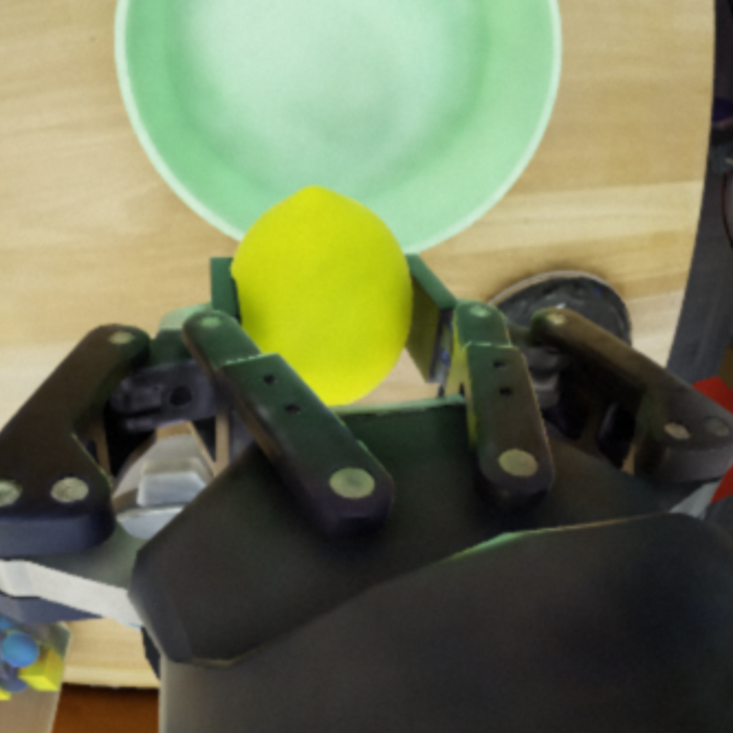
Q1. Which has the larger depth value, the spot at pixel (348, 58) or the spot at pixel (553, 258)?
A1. The spot at pixel (553, 258)

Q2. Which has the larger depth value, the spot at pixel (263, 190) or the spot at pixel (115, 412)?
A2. The spot at pixel (263, 190)

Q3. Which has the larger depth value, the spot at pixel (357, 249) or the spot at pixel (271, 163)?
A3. The spot at pixel (271, 163)

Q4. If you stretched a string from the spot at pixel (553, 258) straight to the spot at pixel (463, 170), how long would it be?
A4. 9.4 cm

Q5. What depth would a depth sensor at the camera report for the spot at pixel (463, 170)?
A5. 22.2 cm

